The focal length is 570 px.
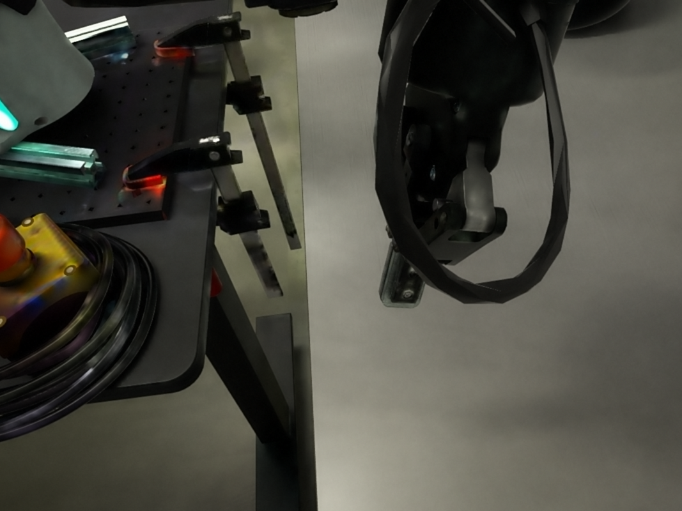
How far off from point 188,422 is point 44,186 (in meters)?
1.002

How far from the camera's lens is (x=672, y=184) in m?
0.525

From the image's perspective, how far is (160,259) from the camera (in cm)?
48.0

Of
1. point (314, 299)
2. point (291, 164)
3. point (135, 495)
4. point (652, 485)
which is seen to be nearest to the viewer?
point (652, 485)

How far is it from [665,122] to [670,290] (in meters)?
0.221

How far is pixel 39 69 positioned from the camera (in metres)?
0.526

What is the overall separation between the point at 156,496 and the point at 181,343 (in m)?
1.047

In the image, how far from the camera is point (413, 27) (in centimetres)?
9.3

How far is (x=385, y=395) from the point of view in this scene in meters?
0.425

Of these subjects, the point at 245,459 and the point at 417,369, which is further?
the point at 245,459

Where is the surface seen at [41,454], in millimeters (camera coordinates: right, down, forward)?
(-721, 480, 1401)

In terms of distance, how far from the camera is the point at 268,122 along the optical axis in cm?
211.3

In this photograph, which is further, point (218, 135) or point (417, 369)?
point (218, 135)

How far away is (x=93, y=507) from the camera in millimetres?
1308

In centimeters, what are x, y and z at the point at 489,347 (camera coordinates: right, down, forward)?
(11.7, 7.2, 44.0)

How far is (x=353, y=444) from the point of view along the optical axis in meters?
0.405

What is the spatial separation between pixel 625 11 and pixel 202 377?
1229 millimetres

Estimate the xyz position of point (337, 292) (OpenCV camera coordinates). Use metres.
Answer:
(-0.003, 0.032, 0.488)

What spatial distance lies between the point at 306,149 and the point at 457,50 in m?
0.407

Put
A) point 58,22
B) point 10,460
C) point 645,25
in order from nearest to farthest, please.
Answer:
1. point 645,25
2. point 58,22
3. point 10,460

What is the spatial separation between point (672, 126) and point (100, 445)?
4.506ft

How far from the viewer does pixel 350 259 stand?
1.668 ft

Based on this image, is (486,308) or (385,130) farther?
(486,308)
